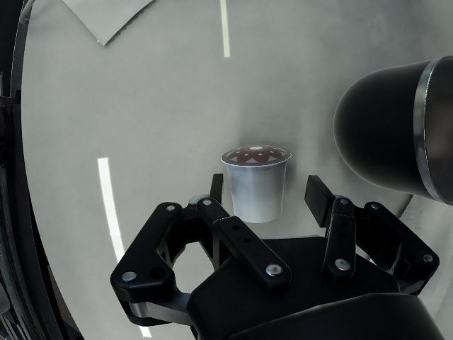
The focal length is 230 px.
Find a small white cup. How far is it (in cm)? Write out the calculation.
Position in the image: (259, 198)
Edge pixels: (256, 145), (256, 223)
Apparent span = 223 - 145 = 78 px
Physical span: about 5.5 cm
Depth = focal length * physical span / apparent span = 230 * 5.5 / 78 = 16.2 cm
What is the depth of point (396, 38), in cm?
17.0
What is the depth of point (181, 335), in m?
0.222
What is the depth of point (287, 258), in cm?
8.3
